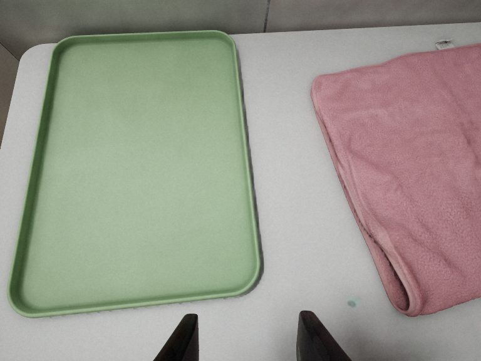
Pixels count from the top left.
(1) Please estimate how far the green tray at pixel column 98, row 198 lies ahead of the gripper tips along its pointing axis.
Solution: Approximately 204 millimetres
(2) can u tell if the green tray at pixel column 98, row 198 is left or right of gripper
Solution: Left
(3) Compute the distance from the fingertips to the spot at column 0, row 159.
Solution: Approximately 385 millimetres
(4) The spot at column 135, row 167, left or right of the fingertips, and how much?
Solution: Left by 136 millimetres
(5) What's the distance from my viewpoint to the spot at column 91, row 53?
Solution: Approximately 368 millimetres
